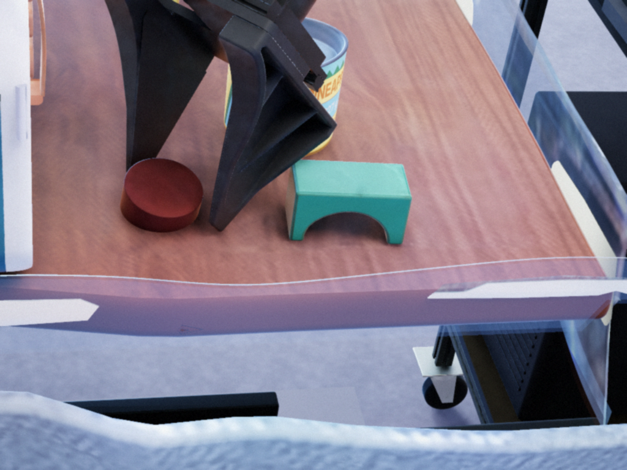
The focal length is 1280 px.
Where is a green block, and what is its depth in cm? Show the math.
Location: (359, 191)
Edge pixels: (285, 199), (410, 204)
Size in pixels = sqrt((410 - 285)^2 + (204 - 199)^2) = 125 px
Actual size ≈ 6.5 cm
Depth = focal length * actual size / size in pixels = 1280 * 6.5 / 125 = 66.6 cm
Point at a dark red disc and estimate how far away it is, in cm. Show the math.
Location: (152, 182)
Edge pixels: (122, 189), (201, 202)
Size in pixels = sqrt((201 - 122)^2 + (202 - 189)^2) = 80 px
Actual size ≈ 4.0 cm
Depth = focal length * actual size / size in pixels = 1280 * 4.0 / 80 = 64.0 cm
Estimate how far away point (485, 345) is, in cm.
139.7
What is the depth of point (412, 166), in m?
0.72
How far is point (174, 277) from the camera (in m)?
0.62
